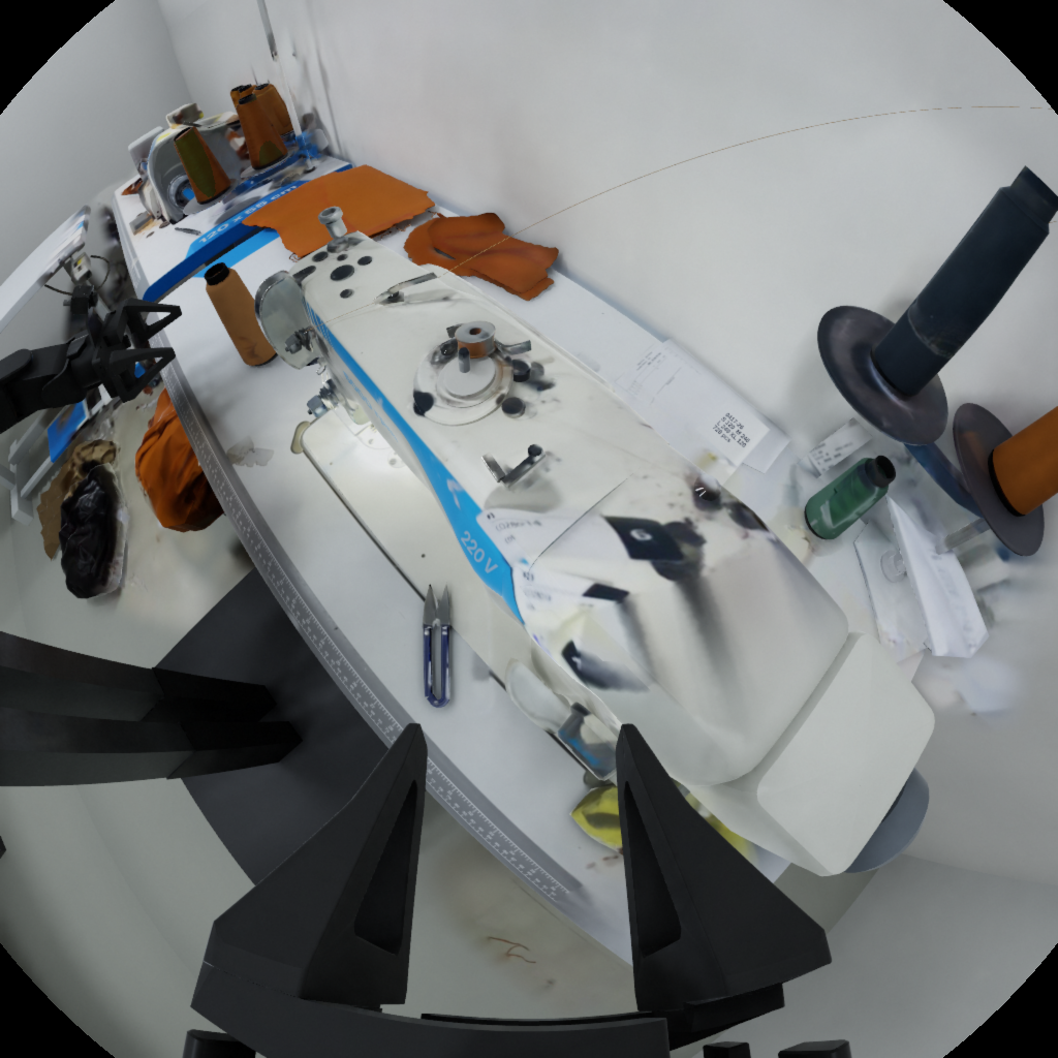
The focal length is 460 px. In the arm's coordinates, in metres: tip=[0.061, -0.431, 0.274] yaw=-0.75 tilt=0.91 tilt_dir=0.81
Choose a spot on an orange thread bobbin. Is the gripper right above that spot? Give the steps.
Orange thread bobbin: at (464, 335)
Going straight down, the gripper lands at: (520, 712)
Error right in the picture ≈ -0.029 m
Error up in the picture ≈ 0.177 m
Picture right, in the arm's axes = (cos(yaw), sin(yaw)) = (cos(-0.75), sin(-0.75)) = (0.732, -0.682)
Picture up, in the arm's axes = (-sin(yaw), cos(yaw)) = (0.682, 0.732)
Move = error right * picture right + error up * picture up = -0.029 * (0.732, -0.682) + 0.177 * (0.682, 0.732) = (0.099, 0.149) m
New position = tip + move = (0.061, -0.431) + (0.099, 0.149) = (0.160, -0.282) m
Length of the move = sqrt(0.099^2 + 0.149^2) = 0.179 m
Lined up (within 0.02 m)? 0.179 >= 0.02, so no
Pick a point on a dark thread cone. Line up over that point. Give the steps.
Dark thread cone: at (953, 322)
Going straight down, the gripper lands at: (520, 712)
Error right in the picture ≈ 0.264 m
Error up in the picture ≈ 0.196 m
Picture right, in the arm's axes = (cos(yaw), sin(yaw)) = (cos(-0.75), sin(-0.75)) = (0.732, -0.682)
Picture up, in the arm's axes = (-sin(yaw), cos(yaw)) = (0.682, 0.732)
Move = error right * picture right + error up * picture up = 0.264 * (0.732, -0.682) + 0.196 * (0.682, 0.732) = (0.327, -0.037) m
New position = tip + move = (0.061, -0.431) + (0.327, -0.037) = (0.388, -0.468) m
Length of the move = sqrt(0.327^2 + (-0.037)^2) = 0.329 m
Lined up before the move (within 0.02 m)? 0.329 >= 0.02, so no
